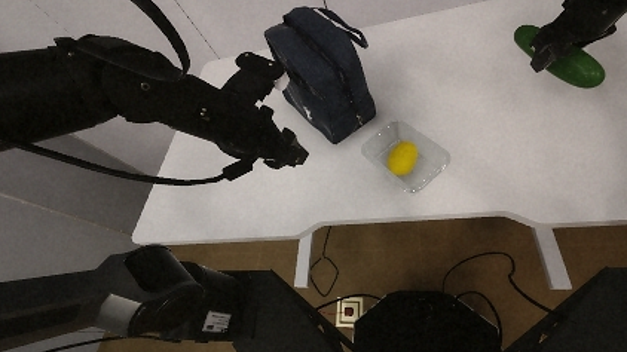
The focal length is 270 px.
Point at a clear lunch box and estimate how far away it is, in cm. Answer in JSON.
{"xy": [422, 174], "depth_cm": 49.5}
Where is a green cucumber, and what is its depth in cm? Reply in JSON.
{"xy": [568, 69], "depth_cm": 40.8}
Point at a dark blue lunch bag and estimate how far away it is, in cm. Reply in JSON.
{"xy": [336, 86], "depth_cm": 47.0}
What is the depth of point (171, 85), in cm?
22.3
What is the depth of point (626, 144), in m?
0.438
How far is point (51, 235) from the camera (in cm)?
107.0
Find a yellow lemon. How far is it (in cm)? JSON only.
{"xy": [406, 149], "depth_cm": 47.6}
